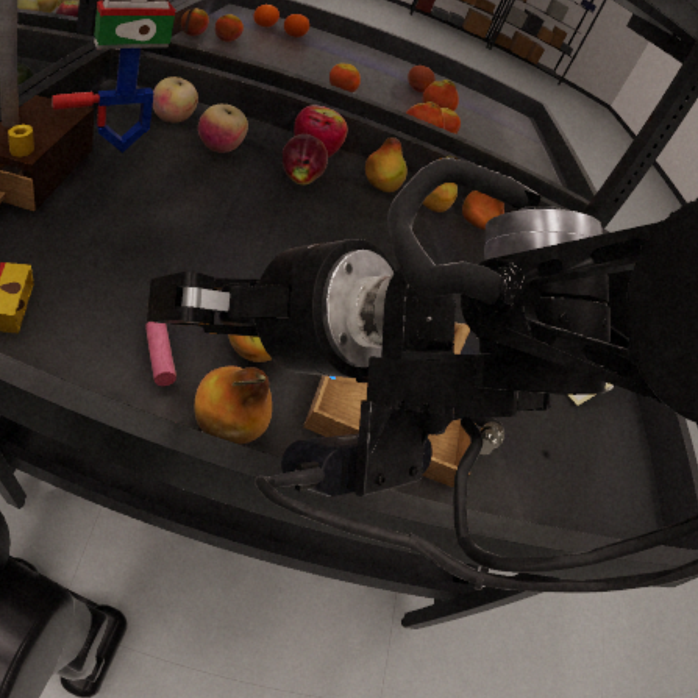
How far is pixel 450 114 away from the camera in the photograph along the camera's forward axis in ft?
3.452

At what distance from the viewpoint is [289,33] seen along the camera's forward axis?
1.253 m

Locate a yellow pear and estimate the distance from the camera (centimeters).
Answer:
(224,416), 43.0 centimeters

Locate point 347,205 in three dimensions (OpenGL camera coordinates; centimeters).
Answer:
(0.0, 23.5, -79.0)

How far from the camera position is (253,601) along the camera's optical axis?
1093mm

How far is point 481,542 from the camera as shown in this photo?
44.3 cm

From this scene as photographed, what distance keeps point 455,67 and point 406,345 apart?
1587 millimetres

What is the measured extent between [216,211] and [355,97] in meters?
0.455

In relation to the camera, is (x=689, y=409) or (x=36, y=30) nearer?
(x=689, y=409)

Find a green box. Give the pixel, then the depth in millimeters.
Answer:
[156,28], 381 millimeters

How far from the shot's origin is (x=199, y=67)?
79.9 cm

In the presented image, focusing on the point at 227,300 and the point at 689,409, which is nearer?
the point at 689,409

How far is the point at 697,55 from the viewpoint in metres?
0.667

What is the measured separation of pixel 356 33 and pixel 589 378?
161.6 centimetres

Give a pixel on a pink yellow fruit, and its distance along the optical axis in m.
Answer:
(224,122), 0.704 m

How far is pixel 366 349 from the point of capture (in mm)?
260

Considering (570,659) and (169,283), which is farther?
(570,659)

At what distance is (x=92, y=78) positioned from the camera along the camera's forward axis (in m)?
0.749

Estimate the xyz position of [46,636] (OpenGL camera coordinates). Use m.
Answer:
(-0.176, -0.179, -0.225)

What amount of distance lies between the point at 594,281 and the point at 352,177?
2.428 ft
